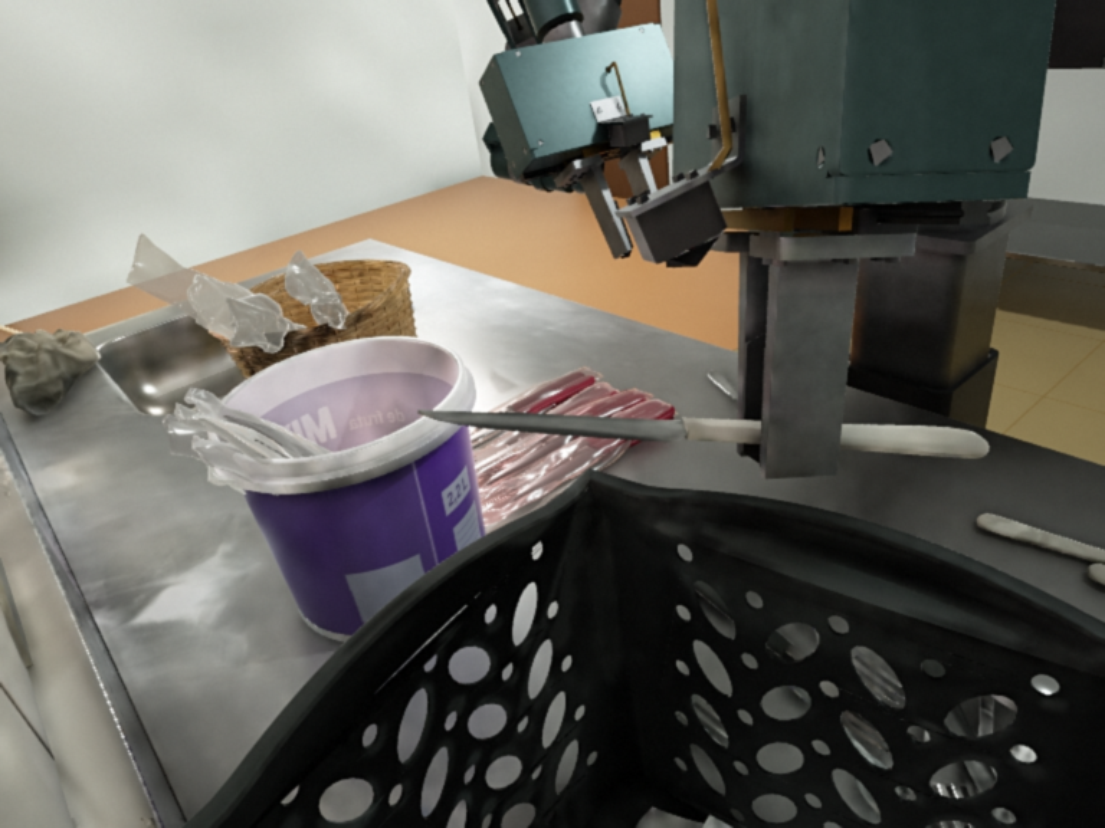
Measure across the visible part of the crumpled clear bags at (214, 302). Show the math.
Actual size ≈ 16.3 cm
Edge pixels: (132, 261), (283, 337)
Apparent size = √((283 − 132)² + (337 − 261)²) = 169 px
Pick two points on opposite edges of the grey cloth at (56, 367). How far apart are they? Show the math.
Actual size ≈ 13.0 cm
Edge pixels: (5, 379), (100, 357)
Apparent size = √((100 − 5)² + (379 − 357)²) = 98 px
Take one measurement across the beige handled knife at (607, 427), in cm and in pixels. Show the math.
Actual size ≈ 10.1 cm
Edge pixels: (450, 422), (760, 432)
Apparent size = √((760 − 450)² + (432 − 422)²) = 310 px
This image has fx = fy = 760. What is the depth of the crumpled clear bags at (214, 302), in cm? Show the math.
Distance from the camera = focal length × actual size ÷ apparent size = 760 × 16.3 ÷ 169 = 73.3 cm
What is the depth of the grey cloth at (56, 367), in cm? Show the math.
Distance from the camera = focal length × actual size ÷ apparent size = 760 × 13.0 ÷ 98 = 100.8 cm
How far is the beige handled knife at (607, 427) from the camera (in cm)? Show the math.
Distance from the camera = focal length × actual size ÷ apparent size = 760 × 10.1 ÷ 310 = 24.8 cm
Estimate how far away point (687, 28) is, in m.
0.271
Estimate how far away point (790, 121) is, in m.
0.184
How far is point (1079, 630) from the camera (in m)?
0.251
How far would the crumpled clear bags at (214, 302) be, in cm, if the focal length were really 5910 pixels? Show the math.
Distance from the camera = focal length × actual size ÷ apparent size = 5910 × 16.3 ÷ 169 = 570.0 cm
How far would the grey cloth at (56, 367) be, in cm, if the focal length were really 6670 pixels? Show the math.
Distance from the camera = focal length × actual size ÷ apparent size = 6670 × 13.0 ÷ 98 = 884.8 cm
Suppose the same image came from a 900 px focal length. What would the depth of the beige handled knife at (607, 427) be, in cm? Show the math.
Distance from the camera = focal length × actual size ÷ apparent size = 900 × 10.1 ÷ 310 = 29.3 cm
